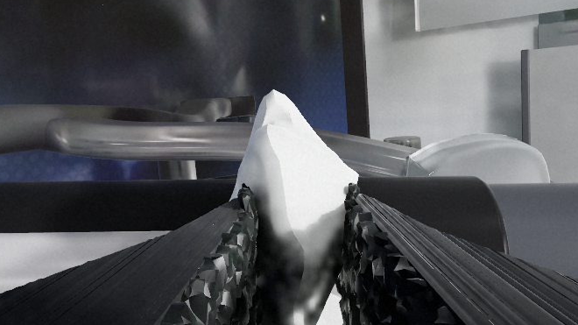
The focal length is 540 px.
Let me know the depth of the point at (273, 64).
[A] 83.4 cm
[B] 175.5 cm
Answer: [B] 175.5 cm
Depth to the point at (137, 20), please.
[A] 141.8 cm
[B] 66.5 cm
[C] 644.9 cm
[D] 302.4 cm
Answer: [A] 141.8 cm
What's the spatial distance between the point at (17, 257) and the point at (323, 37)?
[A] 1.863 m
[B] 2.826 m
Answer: [A] 1.863 m
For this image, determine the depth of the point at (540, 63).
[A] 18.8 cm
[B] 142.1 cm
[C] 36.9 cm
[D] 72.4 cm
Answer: [B] 142.1 cm
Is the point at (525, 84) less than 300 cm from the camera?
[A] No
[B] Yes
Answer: [B] Yes
